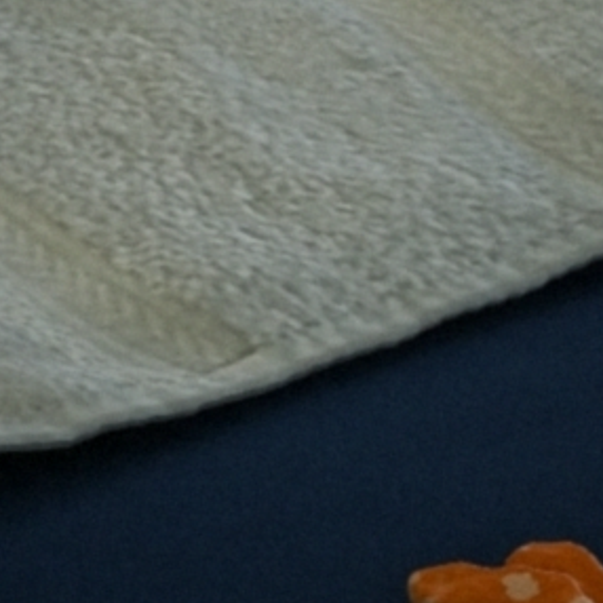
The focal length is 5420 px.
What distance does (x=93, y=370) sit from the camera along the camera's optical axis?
0.79 m

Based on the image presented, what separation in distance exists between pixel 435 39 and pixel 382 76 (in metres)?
0.02

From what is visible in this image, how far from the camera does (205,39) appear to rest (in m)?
0.89

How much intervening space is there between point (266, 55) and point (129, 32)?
0.077ft

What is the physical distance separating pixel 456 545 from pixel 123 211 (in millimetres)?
97

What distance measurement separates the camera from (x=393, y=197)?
2.767 feet

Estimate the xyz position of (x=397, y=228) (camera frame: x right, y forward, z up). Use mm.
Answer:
(15, 836, 11)

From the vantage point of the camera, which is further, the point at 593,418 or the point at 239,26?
the point at 239,26

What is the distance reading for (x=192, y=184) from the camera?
0.84m

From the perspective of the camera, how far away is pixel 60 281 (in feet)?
2.70

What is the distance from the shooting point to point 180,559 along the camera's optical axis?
2.489ft

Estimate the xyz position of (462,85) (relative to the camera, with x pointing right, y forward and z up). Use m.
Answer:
(0.026, 0.881, 0.035)

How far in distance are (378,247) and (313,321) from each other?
0.079 feet

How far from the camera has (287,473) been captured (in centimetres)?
78.1

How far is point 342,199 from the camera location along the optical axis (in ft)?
2.76
